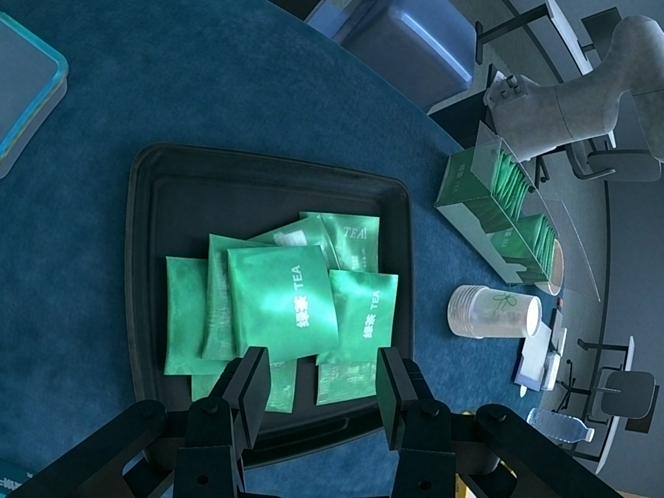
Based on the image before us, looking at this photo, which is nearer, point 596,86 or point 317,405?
point 317,405

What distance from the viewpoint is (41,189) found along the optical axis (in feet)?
0.585

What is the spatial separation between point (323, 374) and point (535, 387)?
0.585 meters

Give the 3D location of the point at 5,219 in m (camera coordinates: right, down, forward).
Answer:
(-0.269, -0.025, 0.159)

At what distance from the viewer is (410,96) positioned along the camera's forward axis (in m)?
0.533

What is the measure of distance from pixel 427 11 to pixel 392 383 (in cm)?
55.7

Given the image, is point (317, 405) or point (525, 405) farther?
point (525, 405)

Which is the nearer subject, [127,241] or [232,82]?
[127,241]

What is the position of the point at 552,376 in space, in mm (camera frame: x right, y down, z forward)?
(532, 309, 589)

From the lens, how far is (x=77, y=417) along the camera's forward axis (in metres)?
0.180

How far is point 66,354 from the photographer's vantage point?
0.602 feet

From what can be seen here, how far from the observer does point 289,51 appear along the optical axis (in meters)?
0.304

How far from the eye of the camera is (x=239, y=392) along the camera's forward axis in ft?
0.280

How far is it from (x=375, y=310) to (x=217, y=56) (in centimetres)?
30.7

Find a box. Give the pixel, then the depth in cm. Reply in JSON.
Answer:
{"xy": [502, 227], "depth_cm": 36.8}

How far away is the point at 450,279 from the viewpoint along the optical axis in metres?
0.417

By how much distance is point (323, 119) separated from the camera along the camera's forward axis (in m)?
0.323

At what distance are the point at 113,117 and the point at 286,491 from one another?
41.1cm
